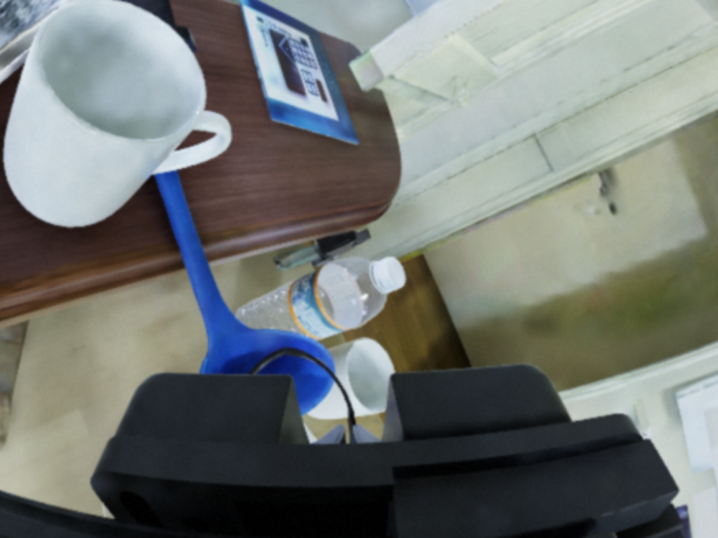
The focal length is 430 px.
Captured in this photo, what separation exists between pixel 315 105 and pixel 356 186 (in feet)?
0.31

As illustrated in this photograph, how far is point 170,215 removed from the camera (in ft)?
0.81

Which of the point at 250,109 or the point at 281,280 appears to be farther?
the point at 281,280

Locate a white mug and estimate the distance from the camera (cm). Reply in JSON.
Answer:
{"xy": [92, 137], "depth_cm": 12.9}

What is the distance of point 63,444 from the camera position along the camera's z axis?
27.4 centimetres

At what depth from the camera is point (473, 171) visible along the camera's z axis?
163.1 centimetres

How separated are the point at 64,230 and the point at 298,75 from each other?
30.8cm

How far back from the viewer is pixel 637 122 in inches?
49.26

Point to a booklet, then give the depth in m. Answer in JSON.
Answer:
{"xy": [320, 103], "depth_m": 0.437}

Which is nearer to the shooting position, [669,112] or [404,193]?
[669,112]

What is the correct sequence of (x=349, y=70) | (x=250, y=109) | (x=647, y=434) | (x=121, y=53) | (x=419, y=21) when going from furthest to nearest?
(x=647, y=434) → (x=349, y=70) → (x=419, y=21) → (x=250, y=109) → (x=121, y=53)

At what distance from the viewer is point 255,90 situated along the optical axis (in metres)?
0.36

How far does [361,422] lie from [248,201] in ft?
1.18

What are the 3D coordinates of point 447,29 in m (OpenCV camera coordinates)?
(0.107, -0.284, 0.454)

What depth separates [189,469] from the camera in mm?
36

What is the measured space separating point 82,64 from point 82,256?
102mm

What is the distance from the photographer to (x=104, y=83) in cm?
19.1

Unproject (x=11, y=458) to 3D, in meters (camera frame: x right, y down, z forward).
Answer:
(-0.265, 0.147, 0.235)

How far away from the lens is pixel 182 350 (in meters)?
0.40
